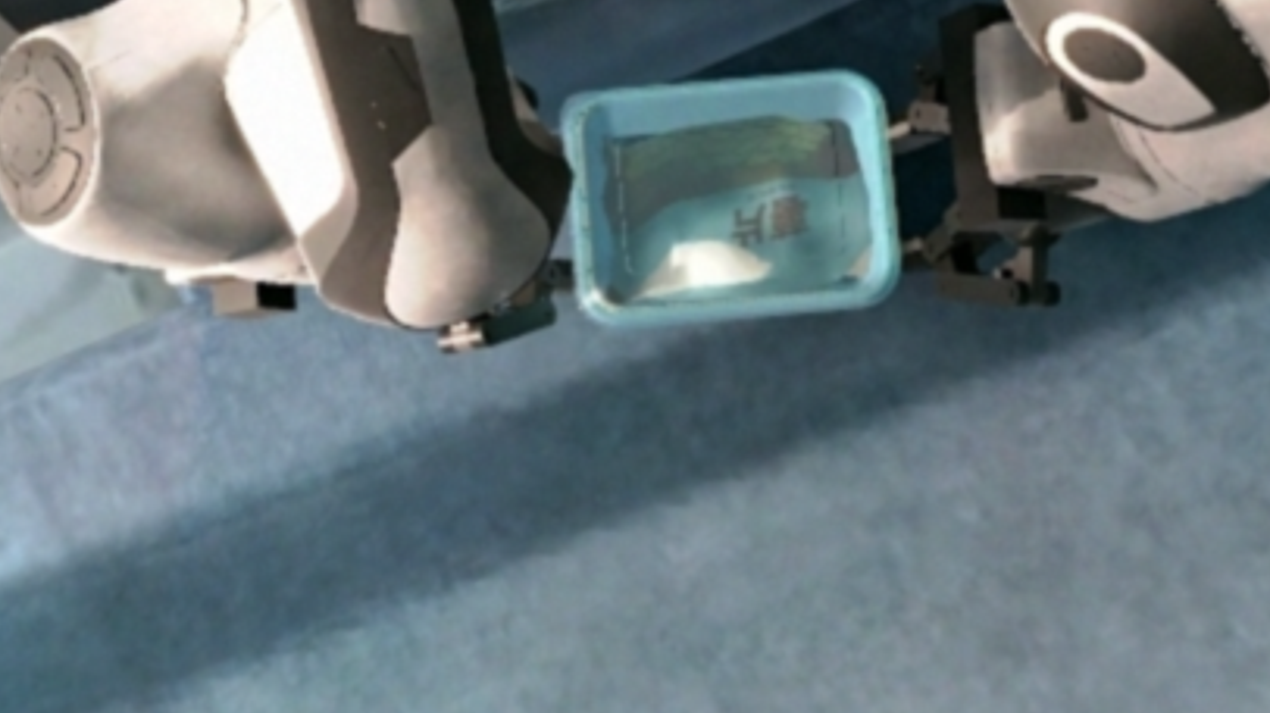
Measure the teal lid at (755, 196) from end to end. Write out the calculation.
Physical size: about 14.7 cm
Edge pixels: (569, 214), (891, 184)
Size in pixels = sqrt((891 - 569)^2 + (214 - 184)^2) = 323 px
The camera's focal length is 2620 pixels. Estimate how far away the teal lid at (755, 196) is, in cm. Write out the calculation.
Depth = focal length * physical size / size in pixels = 2620 * 14.7 / 323 = 119.2 cm
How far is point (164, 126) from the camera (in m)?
0.943
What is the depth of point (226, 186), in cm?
97.2
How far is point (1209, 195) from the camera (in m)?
1.050
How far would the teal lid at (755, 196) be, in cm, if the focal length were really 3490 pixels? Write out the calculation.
Depth = focal length * physical size / size in pixels = 3490 * 14.7 / 323 = 158.8 cm
